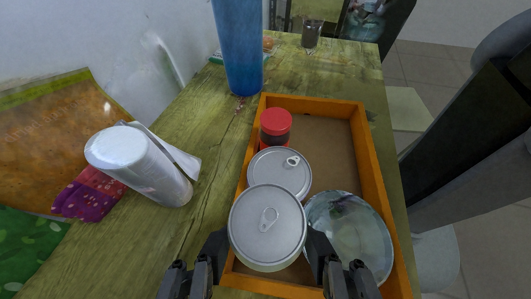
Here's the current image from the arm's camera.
Seen from my wrist camera, is the white roll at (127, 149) above or below my line, and how far?
=> 6.6cm up
Seen from my wrist camera, is the blue water bottle above or below my line, and how far?
=> 27.3cm up
sideways offset the blue water bottle vs gripper
=> 5.2cm to the left
Exercise: find the lateral displacement from the fingertips to the white roll.
=> 16.5cm to the left
What's the along-axis gap between the gripper tips and the blue water bottle?
=> 23.2cm
Camera-to-white roll range?
=> 20.0cm
